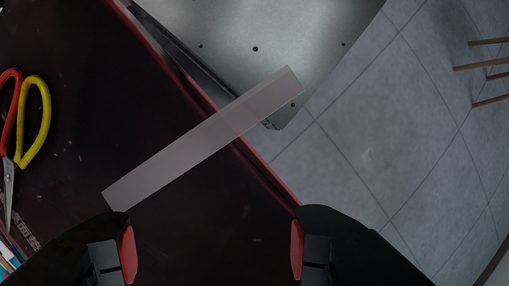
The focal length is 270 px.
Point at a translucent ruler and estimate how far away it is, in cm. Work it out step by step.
Pixel: (208, 138)
Edges: (193, 128), (211, 154)
Apparent size = sqrt((211 - 193)^2 + (154 - 128)^2) = 32 px
True size: about 2.8 cm
Distance = focal length * true size / apparent size = 270 * 2.8 / 32 = 23.6 cm
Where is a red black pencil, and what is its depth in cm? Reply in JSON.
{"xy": [18, 257], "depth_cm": 23.7}
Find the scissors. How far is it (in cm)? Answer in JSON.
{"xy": [13, 166], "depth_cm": 23.1}
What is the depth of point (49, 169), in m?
0.239
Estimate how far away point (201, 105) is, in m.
0.230
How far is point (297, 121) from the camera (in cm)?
97.5
